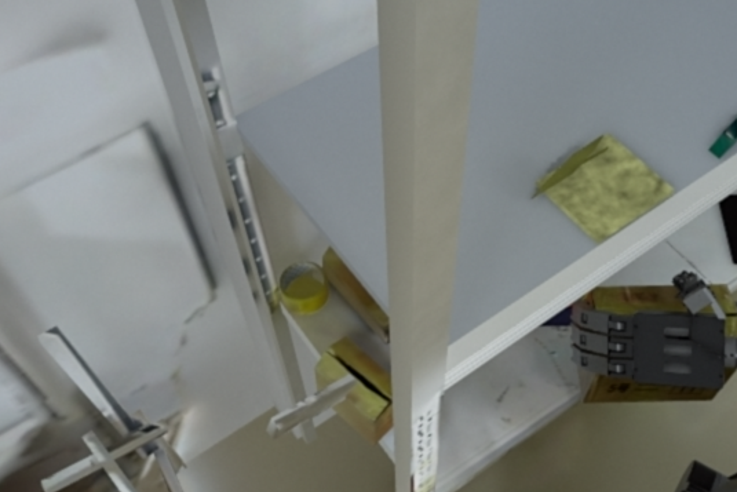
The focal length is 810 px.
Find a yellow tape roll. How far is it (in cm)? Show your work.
Pixel: (299, 283)
Endpoints: (304, 261), (304, 315)
Apparent size = 315 - 261 = 54 px
Actual size ≈ 10.2 cm
Depth = focal length × actual size / apparent size = 810 × 10.2 / 54 = 153.0 cm
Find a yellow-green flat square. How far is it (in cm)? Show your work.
Pixel: (606, 203)
Endpoints: (575, 152), (624, 225)
Apparent size = √((624 - 575)² + (225 - 152)²) = 88 px
Actual size ≈ 11.1 cm
Depth = focal length × actual size / apparent size = 810 × 11.1 / 88 = 102.2 cm
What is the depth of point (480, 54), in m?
1.205
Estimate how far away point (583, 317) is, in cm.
122.2
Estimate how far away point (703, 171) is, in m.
1.075
